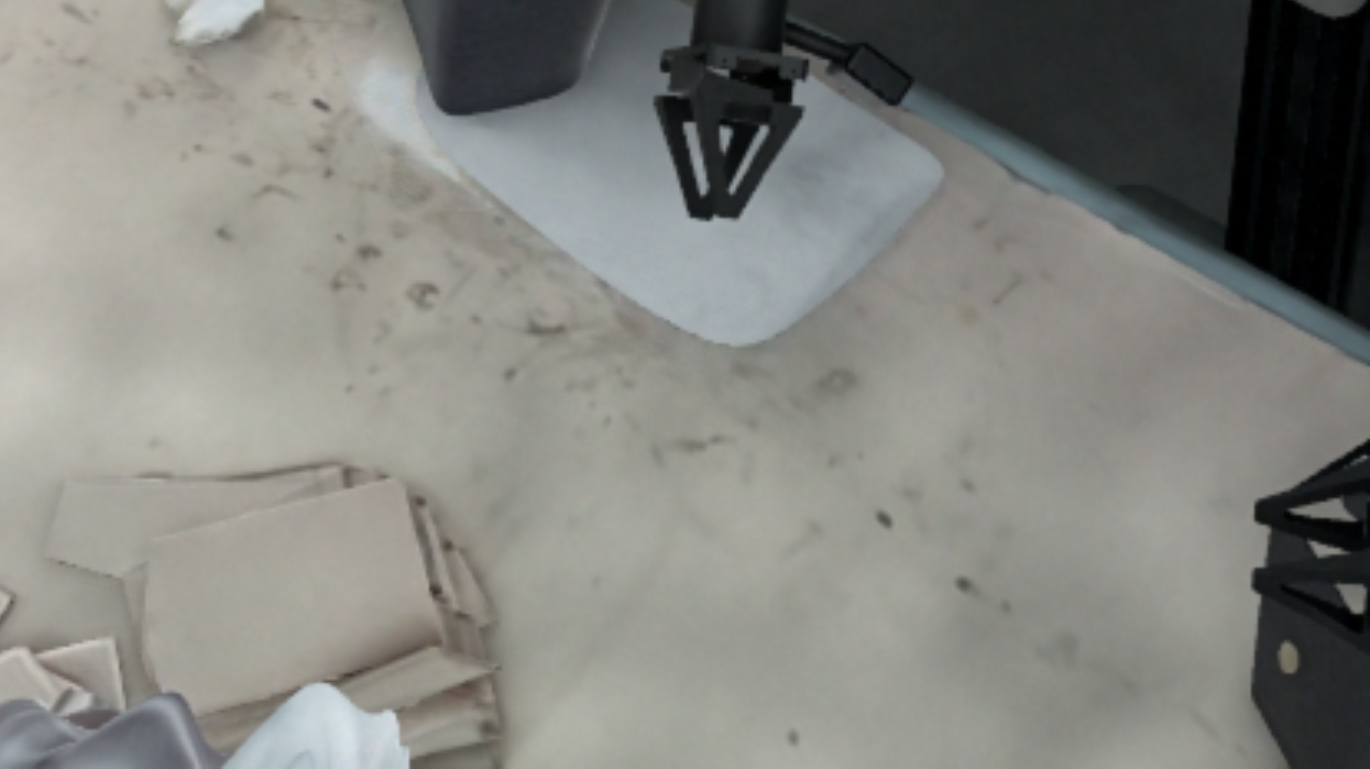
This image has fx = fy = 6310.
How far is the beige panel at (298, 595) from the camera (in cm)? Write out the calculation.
Physical size ≈ 18.2 cm
Edges: (142, 637), (421, 564)
Size in pixels = √((421 - 142)² + (637 - 564)²) = 288 px
Distance from the camera = focal length · physical size / size in pixels = 6310 · 18.2 / 288 = 398.8 cm
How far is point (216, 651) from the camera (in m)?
3.958
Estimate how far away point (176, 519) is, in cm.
403.8
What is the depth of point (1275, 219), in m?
4.384
